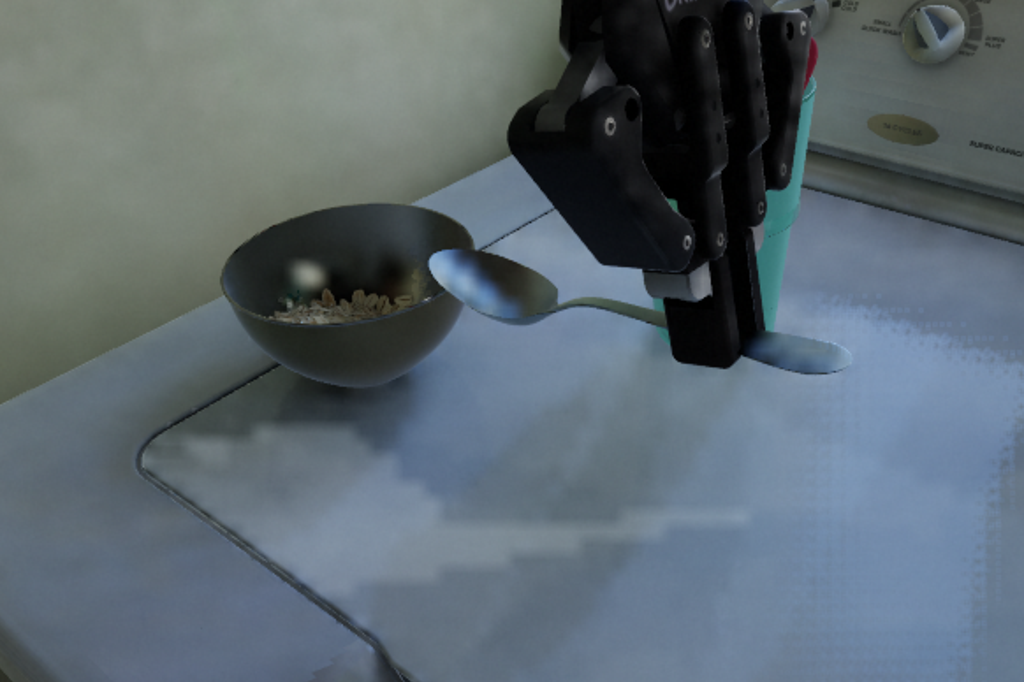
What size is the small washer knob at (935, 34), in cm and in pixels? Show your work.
True size: about 3.8 cm
Opposite edges: (903, 34), (963, 34)
Size in pixels = 963 - 903 = 60 px
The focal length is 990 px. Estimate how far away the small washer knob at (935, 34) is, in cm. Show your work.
Distance = focal length * true size / size in pixels = 990 * 3.8 / 60 = 62.7 cm
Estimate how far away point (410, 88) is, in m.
0.722
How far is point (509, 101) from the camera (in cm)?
81.0
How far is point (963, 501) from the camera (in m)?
0.423
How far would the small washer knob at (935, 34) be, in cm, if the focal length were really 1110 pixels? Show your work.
Distance = focal length * true size / size in pixels = 1110 * 3.8 / 60 = 70.3 cm
